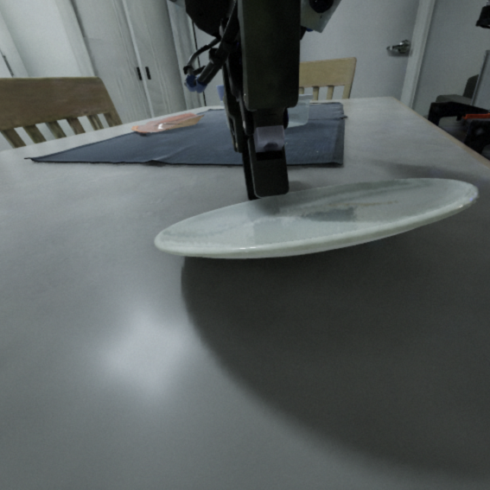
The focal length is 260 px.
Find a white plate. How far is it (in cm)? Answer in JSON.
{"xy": [314, 207], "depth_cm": 16.5}
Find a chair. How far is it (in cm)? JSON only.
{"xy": [4, 105], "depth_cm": 55.5}
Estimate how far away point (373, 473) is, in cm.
6.2
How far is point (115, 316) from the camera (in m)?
0.11
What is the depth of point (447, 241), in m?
0.14
